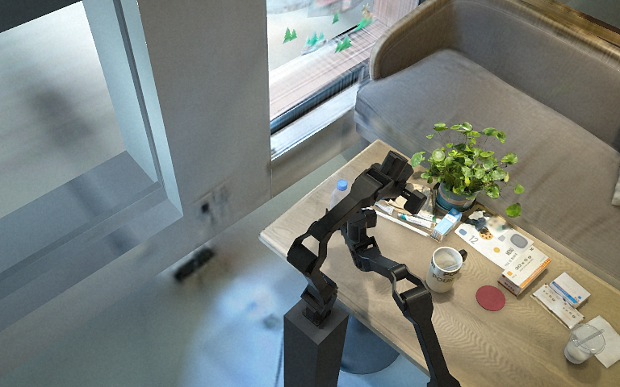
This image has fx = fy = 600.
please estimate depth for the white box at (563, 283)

1.88 m

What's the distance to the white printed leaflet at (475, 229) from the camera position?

2.03 m

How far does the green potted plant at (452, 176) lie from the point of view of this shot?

2.00 m

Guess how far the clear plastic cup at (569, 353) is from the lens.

1.71 m

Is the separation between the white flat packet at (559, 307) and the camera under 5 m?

Yes

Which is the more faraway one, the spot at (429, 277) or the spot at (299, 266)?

The spot at (429, 277)

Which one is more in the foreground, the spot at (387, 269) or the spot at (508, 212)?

The spot at (387, 269)

